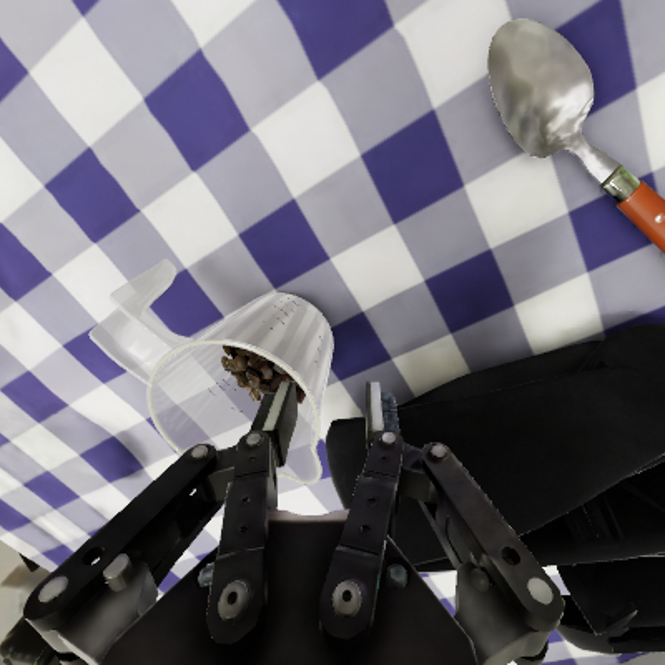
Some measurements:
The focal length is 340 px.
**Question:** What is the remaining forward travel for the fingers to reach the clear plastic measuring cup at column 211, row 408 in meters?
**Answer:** 0.014 m

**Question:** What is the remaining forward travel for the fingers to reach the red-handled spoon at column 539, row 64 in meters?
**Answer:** 0.048 m

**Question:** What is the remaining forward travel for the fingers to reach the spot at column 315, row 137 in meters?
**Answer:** 0.067 m

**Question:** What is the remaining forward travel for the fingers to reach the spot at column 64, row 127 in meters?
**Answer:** 0.079 m

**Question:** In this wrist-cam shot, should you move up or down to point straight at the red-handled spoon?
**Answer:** Up

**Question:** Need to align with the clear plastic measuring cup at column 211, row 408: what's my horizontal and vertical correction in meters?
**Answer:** 0.073 m left, then 0.020 m down

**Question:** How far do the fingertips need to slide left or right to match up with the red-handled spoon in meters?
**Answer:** 0.096 m right

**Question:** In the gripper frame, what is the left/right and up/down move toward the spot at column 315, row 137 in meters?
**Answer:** 0.010 m left, then 0.121 m up

